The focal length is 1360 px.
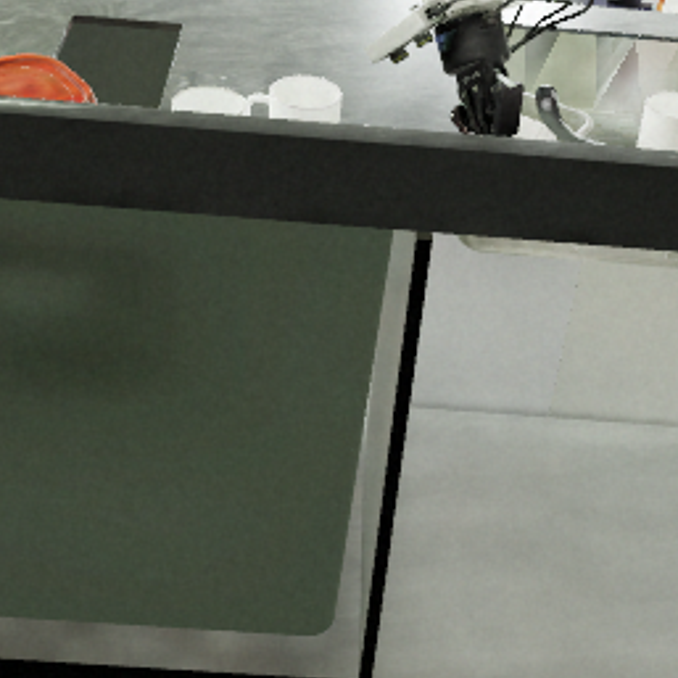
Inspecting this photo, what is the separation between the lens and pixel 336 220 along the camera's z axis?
1420 millimetres

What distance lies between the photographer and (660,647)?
1980 millimetres

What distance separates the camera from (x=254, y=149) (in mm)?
1370

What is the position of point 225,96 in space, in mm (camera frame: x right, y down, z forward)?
(-122, -262, 1456)

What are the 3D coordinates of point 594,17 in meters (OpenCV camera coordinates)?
(0.364, -0.458, 1.903)

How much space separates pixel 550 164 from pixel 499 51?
0.464 feet

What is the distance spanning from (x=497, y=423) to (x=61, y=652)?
841 mm

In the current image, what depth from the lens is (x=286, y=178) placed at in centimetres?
139.0

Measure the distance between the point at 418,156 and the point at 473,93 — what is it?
0.417 feet

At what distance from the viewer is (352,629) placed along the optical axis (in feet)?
6.46

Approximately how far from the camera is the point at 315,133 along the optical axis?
136.9 centimetres

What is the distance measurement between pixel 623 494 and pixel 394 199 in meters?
1.00

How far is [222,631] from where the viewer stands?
1.95m

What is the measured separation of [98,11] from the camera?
5.869 ft

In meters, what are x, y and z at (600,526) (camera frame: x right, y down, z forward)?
(0.417, 0.298, 2.165)

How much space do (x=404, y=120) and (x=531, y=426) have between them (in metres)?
0.87

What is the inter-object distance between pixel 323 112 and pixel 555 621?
93.0cm

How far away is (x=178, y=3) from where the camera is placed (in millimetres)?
1828
